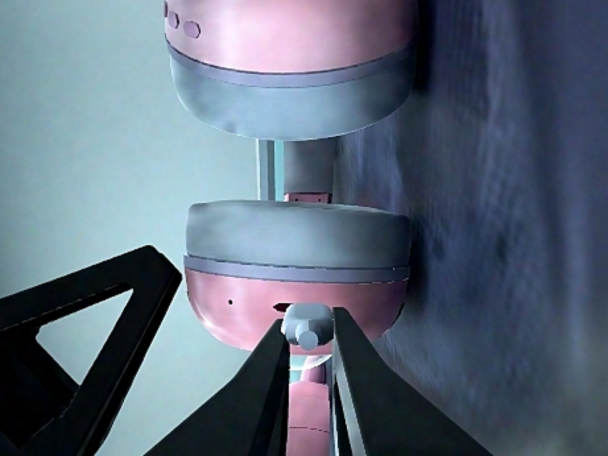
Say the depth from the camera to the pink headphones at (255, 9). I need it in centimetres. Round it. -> 14 cm
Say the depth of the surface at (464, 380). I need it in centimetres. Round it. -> 16 cm
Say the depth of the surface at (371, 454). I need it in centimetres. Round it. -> 7 cm
